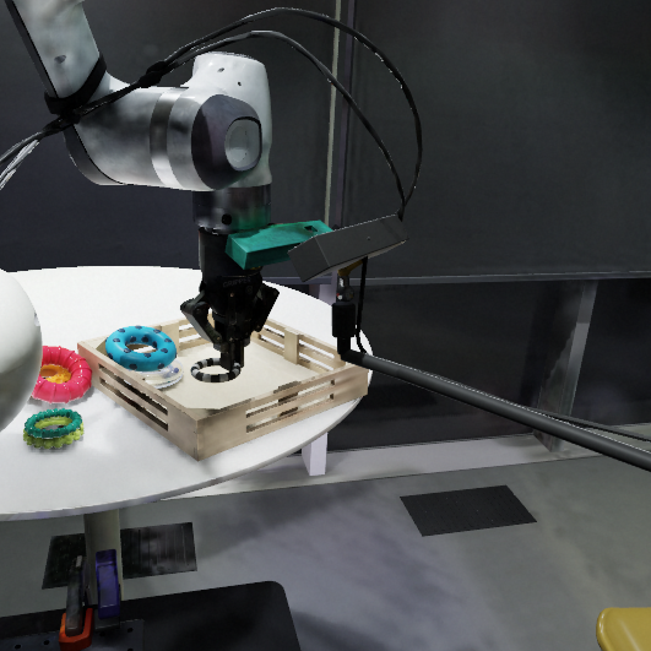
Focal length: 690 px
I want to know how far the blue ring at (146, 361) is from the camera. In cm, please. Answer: Roughly 93 centimeters
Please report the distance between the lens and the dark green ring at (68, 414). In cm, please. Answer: Roughly 84 centimeters
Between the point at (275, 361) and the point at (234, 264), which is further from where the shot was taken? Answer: The point at (275, 361)
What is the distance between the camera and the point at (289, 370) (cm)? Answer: Roughly 103 centimeters
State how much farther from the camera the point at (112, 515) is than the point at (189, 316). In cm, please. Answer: Roughly 41 centimeters
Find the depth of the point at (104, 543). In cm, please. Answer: Roughly 121 centimeters
